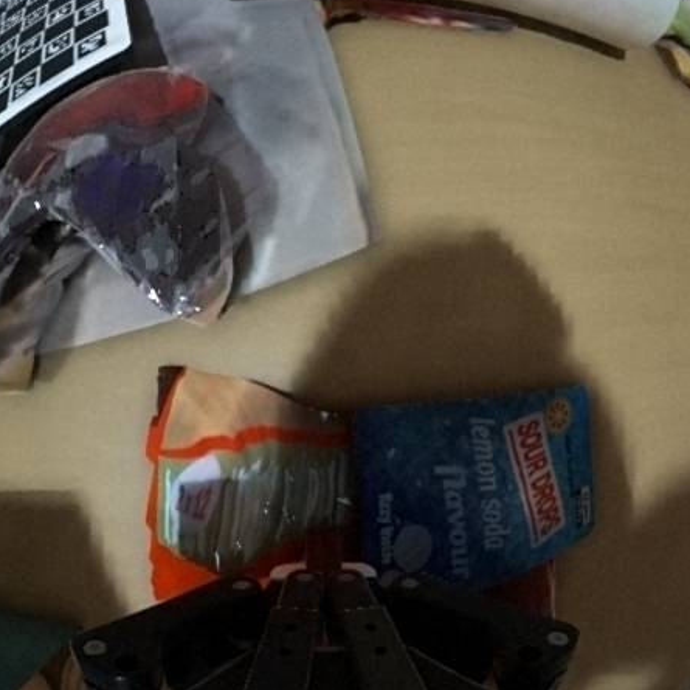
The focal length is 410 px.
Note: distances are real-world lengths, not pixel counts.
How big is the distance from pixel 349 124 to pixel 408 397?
12.9 cm

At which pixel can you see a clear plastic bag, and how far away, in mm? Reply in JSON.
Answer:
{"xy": [179, 214], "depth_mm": 118}

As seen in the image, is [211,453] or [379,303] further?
[379,303]

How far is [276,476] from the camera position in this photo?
153 mm

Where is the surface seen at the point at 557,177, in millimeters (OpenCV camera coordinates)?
(120, -92, 193)

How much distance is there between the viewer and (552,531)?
0.161 metres

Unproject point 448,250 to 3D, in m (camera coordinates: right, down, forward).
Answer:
(0.049, -0.044, 0.182)

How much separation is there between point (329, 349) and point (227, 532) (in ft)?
0.282

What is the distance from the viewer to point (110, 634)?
69mm

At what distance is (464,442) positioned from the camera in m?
0.158

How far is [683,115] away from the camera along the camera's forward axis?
21.6cm

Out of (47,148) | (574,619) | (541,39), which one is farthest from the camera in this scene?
(541,39)

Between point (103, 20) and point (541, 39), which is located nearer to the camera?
point (103, 20)

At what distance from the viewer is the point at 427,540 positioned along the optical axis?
15.1 centimetres

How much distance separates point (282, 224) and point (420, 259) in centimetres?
6.4

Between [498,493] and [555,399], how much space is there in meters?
0.050

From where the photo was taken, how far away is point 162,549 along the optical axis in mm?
138

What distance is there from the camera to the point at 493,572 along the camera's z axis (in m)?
0.152

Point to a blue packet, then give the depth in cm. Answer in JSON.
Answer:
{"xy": [455, 521], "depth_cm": 15.1}
